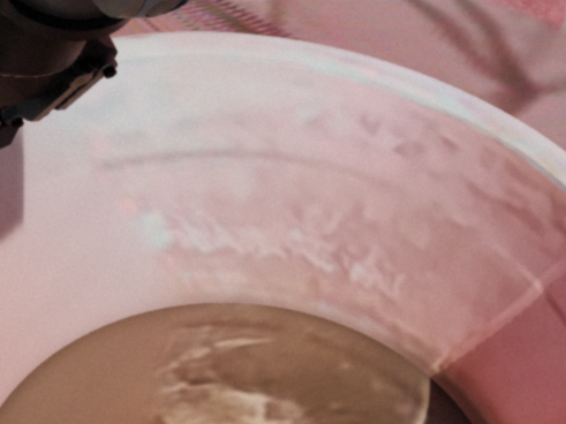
From where this photo was taken, how far away is the surface at [196, 278]? -> The depth is 887 millimetres.
From where this photo was taken, how far away is the surface at [473, 378]? -> Its depth is about 840 millimetres.
Quick sanity check: the surface at [75, 10] more than 800 millimetres out from the camera? Reply YES or NO. -> NO
Under 1600 millimetres from the camera, the surface at [34, 403]? Reply YES or NO. -> YES
